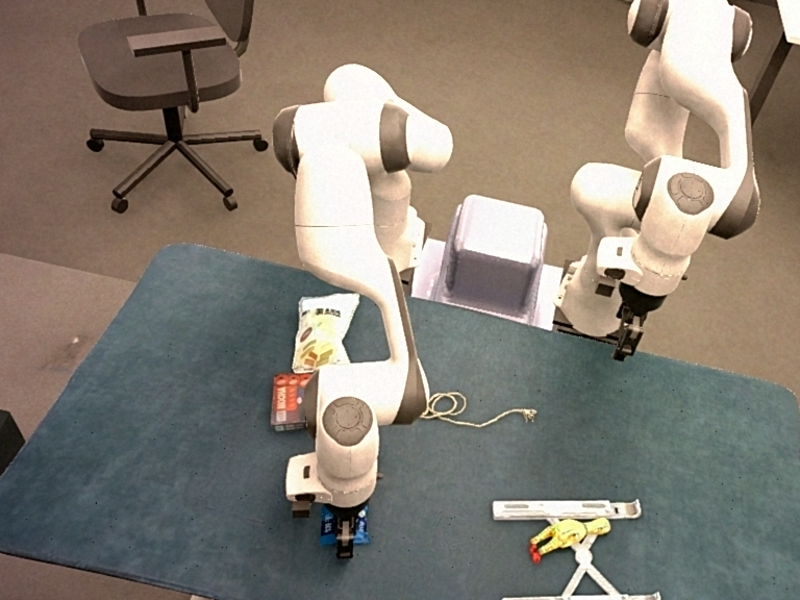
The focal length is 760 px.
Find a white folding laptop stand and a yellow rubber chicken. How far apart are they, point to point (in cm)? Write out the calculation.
White folding laptop stand: at (548, 508), depth ≈ 135.5 cm
Yellow rubber chicken: at (559, 534), depth ≈ 130.2 cm
Difference across the image ≈ 3.5 cm
Depth difference = 135.5 - 130.2 = 5.3 cm
Straight-line distance = √(difference across the image² + depth difference²) = √(3.5² + 5.3²) = 6.4 cm
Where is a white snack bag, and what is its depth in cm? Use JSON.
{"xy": [311, 354], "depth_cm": 147.5}
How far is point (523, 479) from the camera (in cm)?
140.4
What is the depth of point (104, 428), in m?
1.328
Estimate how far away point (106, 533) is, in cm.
120.8
